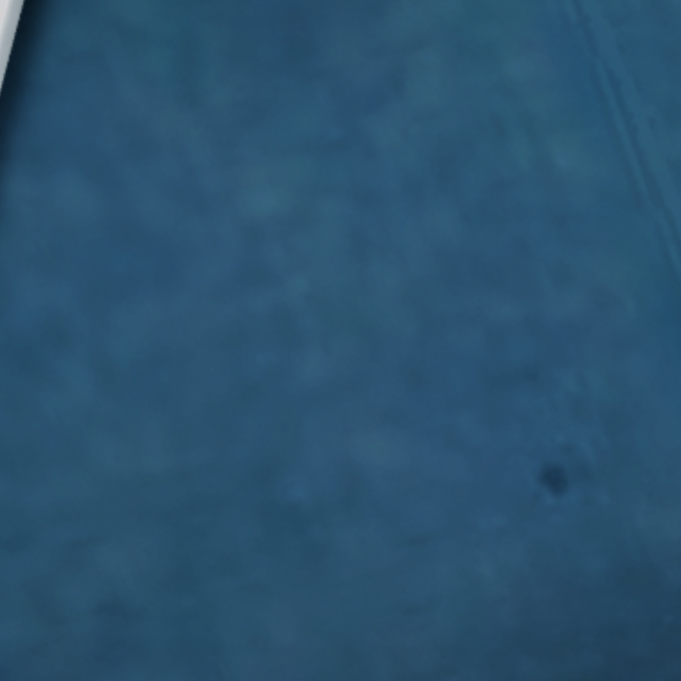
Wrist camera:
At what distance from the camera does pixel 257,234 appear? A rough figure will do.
About 0.32 metres from the camera.

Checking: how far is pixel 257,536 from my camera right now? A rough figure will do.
The depth is 0.33 metres.

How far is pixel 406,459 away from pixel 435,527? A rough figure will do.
I'd say 0.02 metres.

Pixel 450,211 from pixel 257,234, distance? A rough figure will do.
Somewhere around 0.05 metres.

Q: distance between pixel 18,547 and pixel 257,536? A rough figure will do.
Looks like 0.06 metres.

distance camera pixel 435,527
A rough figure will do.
Roughly 0.33 metres.

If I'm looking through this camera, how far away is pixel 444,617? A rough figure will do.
Roughly 0.33 metres.

